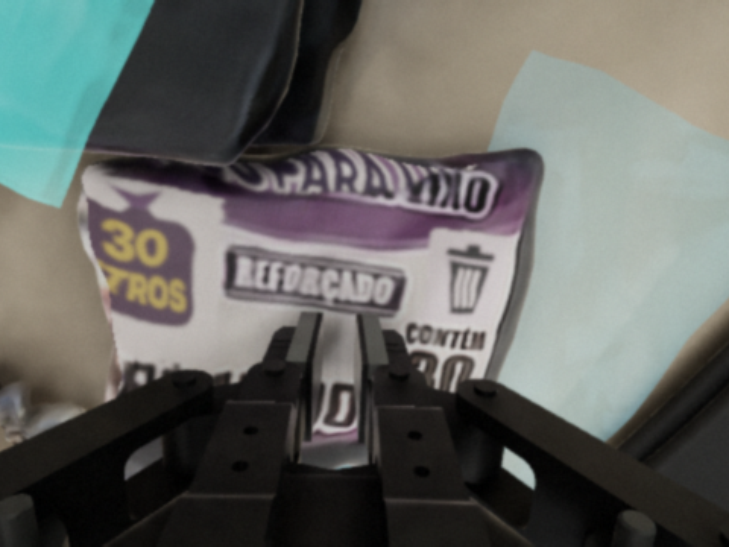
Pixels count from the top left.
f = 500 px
Is the spot at pixel (53, 540) nearer the camera than the spot at pixel (321, 67), or is it the reverse? spot at pixel (53, 540)
Is the spot at pixel (426, 373) nearer the camera than the spot at pixel (509, 424), or is it the reverse? spot at pixel (509, 424)
Is the spot at pixel (245, 456) nearer the camera than the spot at pixel (375, 22), or is it the reverse? spot at pixel (245, 456)
please estimate depth for the spot at pixel (404, 301)
Measure in cm. A rough figure will do. Just the number. 17
Can you estimate how far the spot at pixel (321, 67) is from the spot at pixel (245, 456) in cm? A rough figure will do. Just the number. 12
